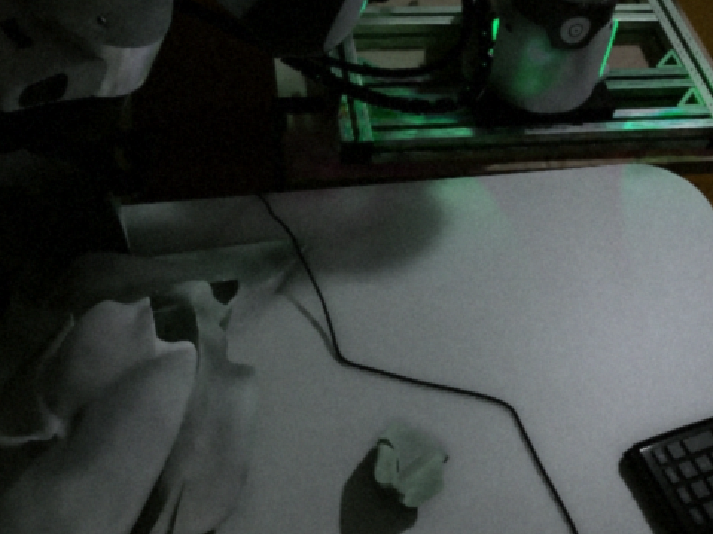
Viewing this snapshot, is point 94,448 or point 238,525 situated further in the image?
point 238,525

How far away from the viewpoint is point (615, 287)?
0.820 meters

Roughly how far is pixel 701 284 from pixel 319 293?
427mm

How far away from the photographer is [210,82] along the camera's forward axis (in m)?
2.058

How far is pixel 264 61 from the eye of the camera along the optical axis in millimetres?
2125

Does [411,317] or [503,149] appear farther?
[503,149]

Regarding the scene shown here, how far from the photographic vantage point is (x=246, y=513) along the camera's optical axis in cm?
65.0

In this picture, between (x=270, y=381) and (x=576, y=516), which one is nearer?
(x=576, y=516)

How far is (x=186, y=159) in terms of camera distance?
188.6 centimetres

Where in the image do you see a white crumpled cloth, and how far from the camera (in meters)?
[81, 458], 0.483 meters

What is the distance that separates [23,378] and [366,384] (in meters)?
0.312

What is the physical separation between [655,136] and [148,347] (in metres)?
0.707

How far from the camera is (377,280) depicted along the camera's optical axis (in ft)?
2.635

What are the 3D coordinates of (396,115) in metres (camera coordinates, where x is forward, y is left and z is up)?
(0.908, -0.048, 0.182)

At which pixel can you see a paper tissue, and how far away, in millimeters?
[413,470], 634 millimeters

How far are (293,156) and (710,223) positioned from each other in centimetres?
50.1

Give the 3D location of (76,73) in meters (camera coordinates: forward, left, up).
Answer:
(0.473, 0.172, 0.119)

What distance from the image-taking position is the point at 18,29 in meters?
0.460

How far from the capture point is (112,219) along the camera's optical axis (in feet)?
2.340
